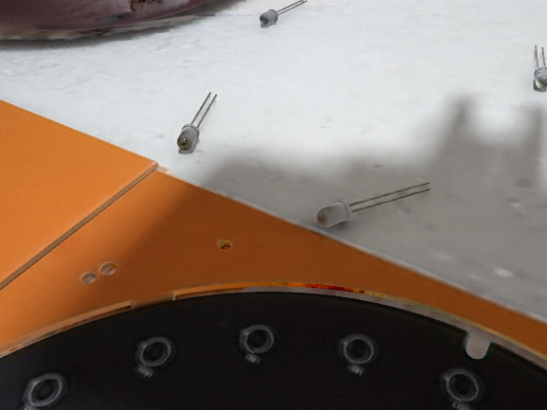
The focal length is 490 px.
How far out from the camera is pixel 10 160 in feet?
0.517

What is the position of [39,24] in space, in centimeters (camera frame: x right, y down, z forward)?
(-9.8, -7.6, 22.4)

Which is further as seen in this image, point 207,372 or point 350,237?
point 350,237

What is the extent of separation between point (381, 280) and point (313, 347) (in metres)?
0.023

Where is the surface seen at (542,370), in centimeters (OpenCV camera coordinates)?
(5.3, 3.3, 9.1)

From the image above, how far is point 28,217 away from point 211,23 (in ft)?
0.434

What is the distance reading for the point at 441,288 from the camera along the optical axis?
0.356ft

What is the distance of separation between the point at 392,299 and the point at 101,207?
0.082m

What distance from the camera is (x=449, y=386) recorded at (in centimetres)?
9.1

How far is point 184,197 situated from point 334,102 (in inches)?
2.62

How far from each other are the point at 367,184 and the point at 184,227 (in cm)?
5.2

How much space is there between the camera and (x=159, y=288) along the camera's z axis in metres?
0.116

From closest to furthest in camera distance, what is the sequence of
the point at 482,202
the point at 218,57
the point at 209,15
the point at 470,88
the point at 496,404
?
the point at 496,404 < the point at 482,202 < the point at 470,88 < the point at 218,57 < the point at 209,15

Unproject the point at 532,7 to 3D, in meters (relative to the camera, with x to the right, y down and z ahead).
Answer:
(0.122, -0.093, 0.225)

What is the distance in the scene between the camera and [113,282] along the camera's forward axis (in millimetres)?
119

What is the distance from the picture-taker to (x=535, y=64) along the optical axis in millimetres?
184

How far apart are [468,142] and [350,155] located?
3.8 centimetres

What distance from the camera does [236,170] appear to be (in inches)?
5.89

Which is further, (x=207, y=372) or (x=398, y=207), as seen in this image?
(x=398, y=207)

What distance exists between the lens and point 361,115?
0.546 ft

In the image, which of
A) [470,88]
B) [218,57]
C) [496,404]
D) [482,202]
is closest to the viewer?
[496,404]

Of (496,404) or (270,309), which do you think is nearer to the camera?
(496,404)

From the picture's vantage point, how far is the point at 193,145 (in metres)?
0.161
